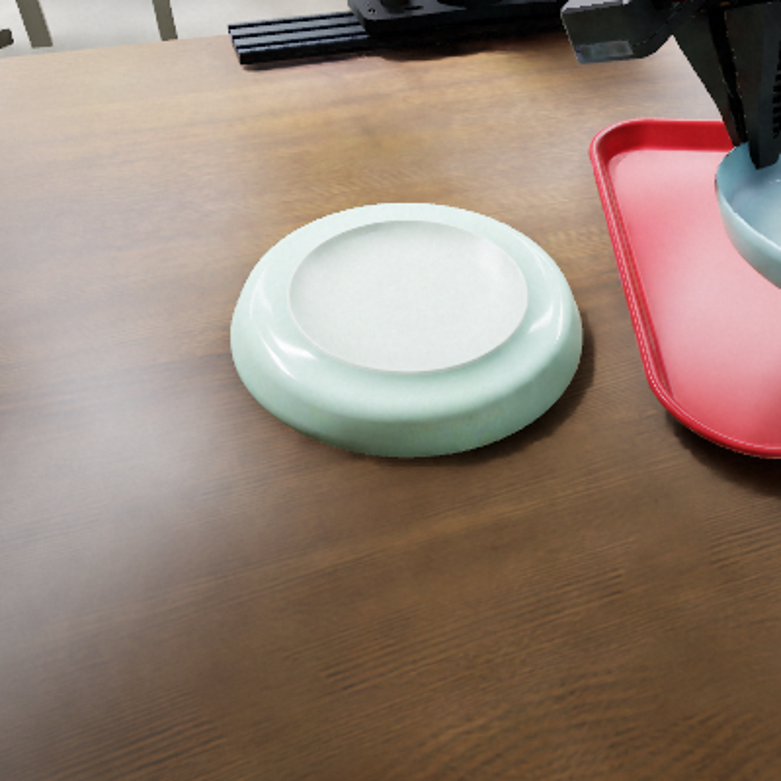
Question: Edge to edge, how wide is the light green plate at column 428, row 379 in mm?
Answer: 173

